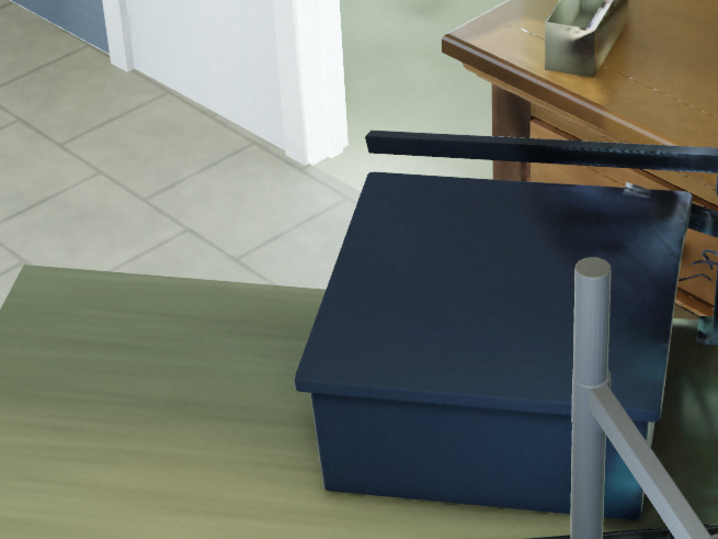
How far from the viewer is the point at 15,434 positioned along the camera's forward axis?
99.65 inches

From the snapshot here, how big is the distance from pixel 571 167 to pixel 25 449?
0.935m

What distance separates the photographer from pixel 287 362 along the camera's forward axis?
261.3 centimetres

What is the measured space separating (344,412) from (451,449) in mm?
124

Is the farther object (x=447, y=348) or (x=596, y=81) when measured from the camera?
(x=596, y=81)

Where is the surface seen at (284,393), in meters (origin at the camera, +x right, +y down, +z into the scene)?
(-0.090, 0.149, 2.567)

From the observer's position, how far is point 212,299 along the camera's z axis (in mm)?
2722

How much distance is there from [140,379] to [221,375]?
0.325 ft

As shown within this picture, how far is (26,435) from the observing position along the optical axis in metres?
2.529

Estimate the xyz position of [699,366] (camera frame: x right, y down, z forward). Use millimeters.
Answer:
(411, 116, 2571)

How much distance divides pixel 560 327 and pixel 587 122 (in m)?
0.640

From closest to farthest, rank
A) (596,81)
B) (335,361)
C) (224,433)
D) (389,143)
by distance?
(335,361)
(224,433)
(389,143)
(596,81)

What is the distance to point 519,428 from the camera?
2.303 m

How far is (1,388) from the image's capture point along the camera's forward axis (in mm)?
2601

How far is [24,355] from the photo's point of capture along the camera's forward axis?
2.649 m

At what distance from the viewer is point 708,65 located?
2941 mm

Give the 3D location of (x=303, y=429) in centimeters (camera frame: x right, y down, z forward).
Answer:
(-6.6, 18.8, 251.3)

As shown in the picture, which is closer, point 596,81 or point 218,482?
point 218,482

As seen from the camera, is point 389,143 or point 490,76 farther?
point 490,76

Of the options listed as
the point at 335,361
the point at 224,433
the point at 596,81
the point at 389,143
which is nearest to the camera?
the point at 335,361

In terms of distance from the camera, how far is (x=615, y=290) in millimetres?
2400

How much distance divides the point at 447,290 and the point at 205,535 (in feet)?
1.268

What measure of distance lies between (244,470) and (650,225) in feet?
1.810
